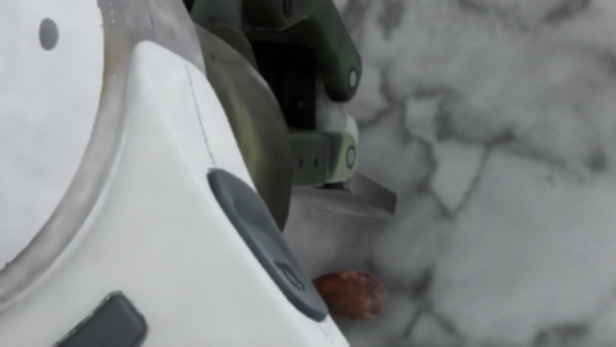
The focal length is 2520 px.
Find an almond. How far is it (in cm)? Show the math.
Position in the image: (367, 302)
Endpoints: (348, 270), (348, 320)
Size in the image = 320 - 270 = 50 px
True size ~ 1.3 cm
Depth = focal length * true size / size in the image = 2520 * 1.3 / 50 = 65.5 cm
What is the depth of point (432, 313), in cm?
64.8
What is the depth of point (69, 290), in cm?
43.3
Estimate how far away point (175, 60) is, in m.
0.446
